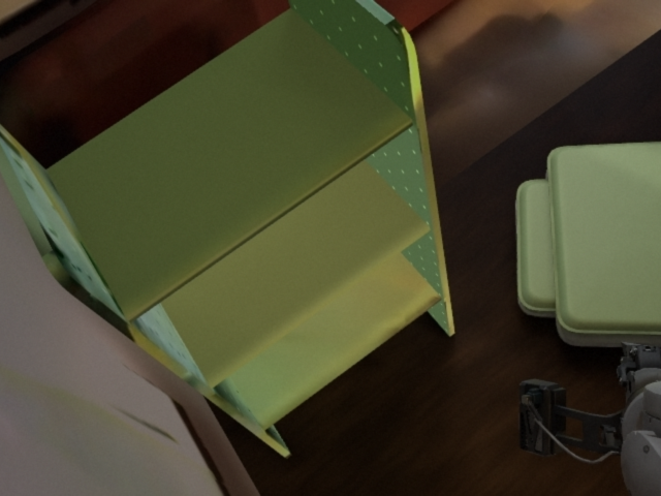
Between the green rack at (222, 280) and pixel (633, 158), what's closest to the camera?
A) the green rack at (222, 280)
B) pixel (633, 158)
A) the green rack at (222, 280)
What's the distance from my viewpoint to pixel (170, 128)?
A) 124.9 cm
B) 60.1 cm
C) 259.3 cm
B) 60.1 cm
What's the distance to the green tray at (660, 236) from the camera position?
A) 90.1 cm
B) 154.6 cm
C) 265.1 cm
A) 90.1 cm
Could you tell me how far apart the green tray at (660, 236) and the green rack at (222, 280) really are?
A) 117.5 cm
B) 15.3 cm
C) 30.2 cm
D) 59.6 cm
D) 59.6 cm
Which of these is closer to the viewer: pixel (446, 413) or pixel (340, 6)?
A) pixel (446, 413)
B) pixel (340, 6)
B) pixel (340, 6)
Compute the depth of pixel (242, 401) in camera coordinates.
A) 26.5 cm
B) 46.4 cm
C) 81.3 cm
C) 81.3 cm
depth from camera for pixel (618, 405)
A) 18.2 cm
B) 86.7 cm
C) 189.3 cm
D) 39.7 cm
B) 86.7 cm
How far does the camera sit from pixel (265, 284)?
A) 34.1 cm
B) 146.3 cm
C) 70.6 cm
C) 70.6 cm
